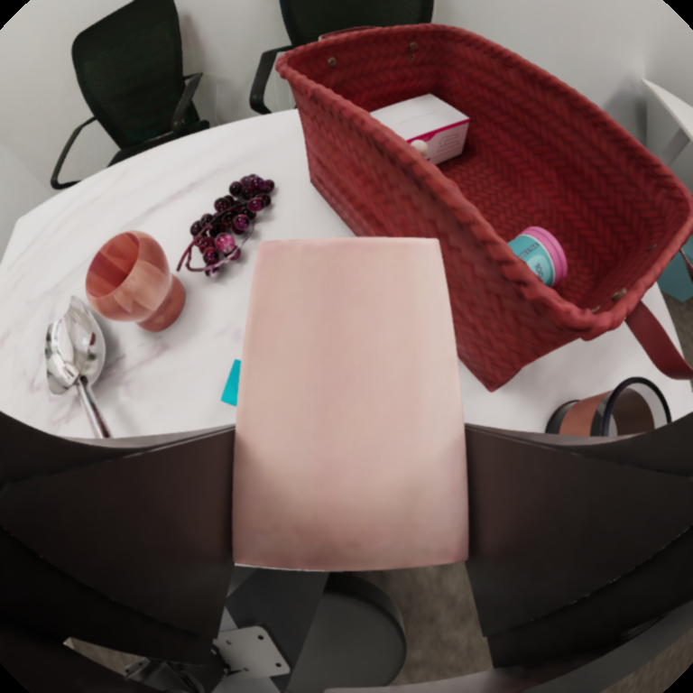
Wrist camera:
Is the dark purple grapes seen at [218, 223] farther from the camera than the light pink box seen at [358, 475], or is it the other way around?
the dark purple grapes

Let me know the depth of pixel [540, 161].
297 mm

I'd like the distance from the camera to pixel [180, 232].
377 mm

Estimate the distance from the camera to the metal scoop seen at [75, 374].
315 mm

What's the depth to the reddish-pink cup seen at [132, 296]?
250 mm

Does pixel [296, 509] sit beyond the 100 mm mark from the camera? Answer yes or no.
no

